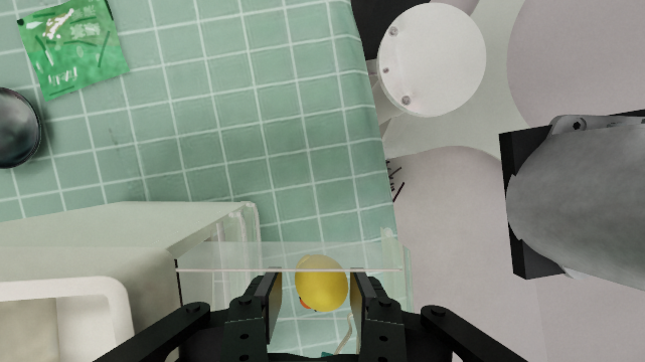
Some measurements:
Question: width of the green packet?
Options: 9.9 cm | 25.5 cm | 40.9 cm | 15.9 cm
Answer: 9.9 cm

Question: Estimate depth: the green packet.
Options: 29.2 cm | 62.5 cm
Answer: 29.2 cm

